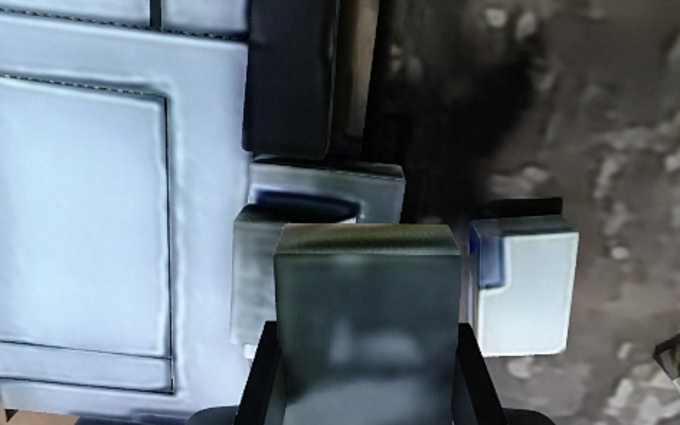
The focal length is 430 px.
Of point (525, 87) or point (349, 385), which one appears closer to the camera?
point (349, 385)

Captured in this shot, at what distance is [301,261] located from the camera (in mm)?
108

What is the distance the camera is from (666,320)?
207 millimetres

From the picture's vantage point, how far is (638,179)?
0.180 m

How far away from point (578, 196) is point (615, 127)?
3.3 centimetres

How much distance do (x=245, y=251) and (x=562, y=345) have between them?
147mm

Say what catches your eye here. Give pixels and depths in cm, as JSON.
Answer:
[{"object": "small white block", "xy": [515, 261], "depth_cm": 17.8}]

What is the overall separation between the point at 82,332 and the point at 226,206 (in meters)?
0.088

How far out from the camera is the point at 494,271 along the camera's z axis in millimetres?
180

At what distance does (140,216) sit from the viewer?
0.551ft

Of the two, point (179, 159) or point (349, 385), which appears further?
point (179, 159)

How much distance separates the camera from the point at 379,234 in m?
0.115

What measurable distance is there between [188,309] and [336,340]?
9.0 cm

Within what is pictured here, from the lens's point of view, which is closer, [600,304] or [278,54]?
[278,54]

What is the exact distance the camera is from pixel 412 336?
116 millimetres

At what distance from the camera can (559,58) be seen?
0.535 ft

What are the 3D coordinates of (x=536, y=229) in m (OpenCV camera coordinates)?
(0.083, 0.007, 0.176)

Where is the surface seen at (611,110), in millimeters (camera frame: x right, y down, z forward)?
(113, -43, 170)
